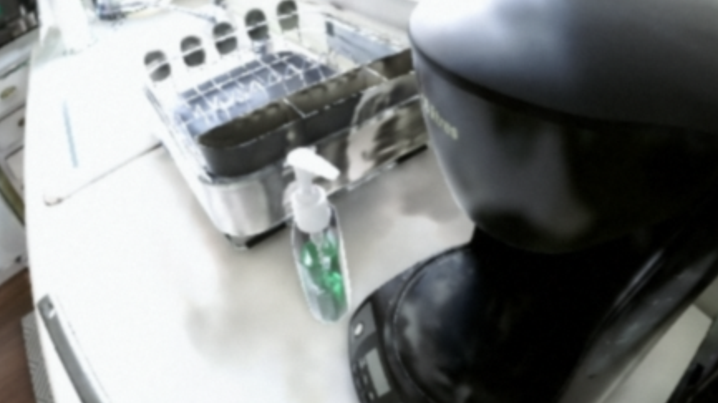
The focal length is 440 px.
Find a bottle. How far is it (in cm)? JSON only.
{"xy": [325, 262], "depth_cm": 33.6}
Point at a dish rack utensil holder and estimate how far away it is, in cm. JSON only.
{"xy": [267, 128], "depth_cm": 42.2}
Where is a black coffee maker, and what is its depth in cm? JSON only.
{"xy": [669, 158], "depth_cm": 12.2}
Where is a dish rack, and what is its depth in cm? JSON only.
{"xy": [252, 201], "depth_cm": 38.8}
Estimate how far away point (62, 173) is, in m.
0.56
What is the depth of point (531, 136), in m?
0.13
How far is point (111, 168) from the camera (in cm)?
57.8
